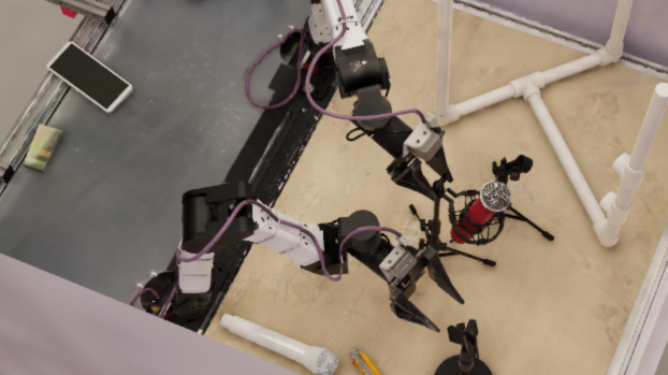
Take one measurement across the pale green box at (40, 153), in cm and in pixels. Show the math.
Real size: about 9.8 cm
Opposite edges: (33, 170), (51, 128)
Apparent size = sqrt((51 - 33)^2 + (170 - 128)^2) = 46 px
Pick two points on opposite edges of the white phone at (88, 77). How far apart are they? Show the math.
Real size: about 8.2 cm
Opposite edges: (78, 92), (100, 62)
Apparent size = sqrt((100 - 78)^2 + (92 - 62)^2) = 37 px
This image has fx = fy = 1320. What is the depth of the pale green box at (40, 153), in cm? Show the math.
Distance = focal length * real size / apparent size = 1320 * 9.8 / 46 = 281.2 cm
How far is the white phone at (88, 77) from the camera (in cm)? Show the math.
Distance = focal length * real size / apparent size = 1320 * 8.2 / 37 = 292.5 cm
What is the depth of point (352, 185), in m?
2.620
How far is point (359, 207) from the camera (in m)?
2.595
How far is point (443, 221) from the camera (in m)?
2.562
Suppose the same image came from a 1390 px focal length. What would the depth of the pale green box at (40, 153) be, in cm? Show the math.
Distance = focal length * real size / apparent size = 1390 * 9.8 / 46 = 296.1 cm
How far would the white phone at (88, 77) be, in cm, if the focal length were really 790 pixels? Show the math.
Distance = focal length * real size / apparent size = 790 * 8.2 / 37 = 175.1 cm
